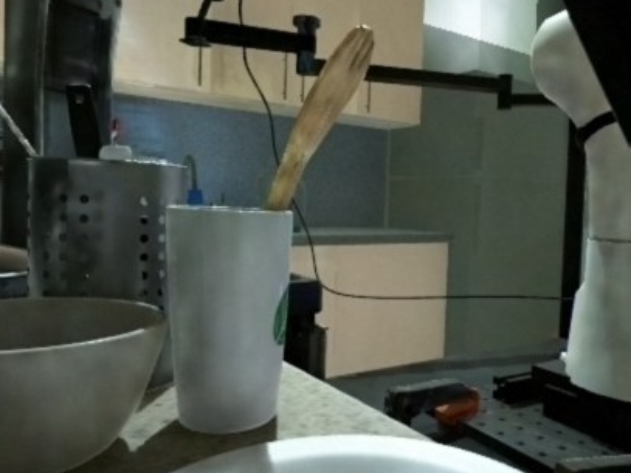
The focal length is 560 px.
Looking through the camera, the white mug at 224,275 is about 15 inches away.
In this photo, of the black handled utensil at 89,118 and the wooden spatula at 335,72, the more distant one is the black handled utensil.
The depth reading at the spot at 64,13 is 33 inches.
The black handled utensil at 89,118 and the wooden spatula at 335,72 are 9 inches apart.
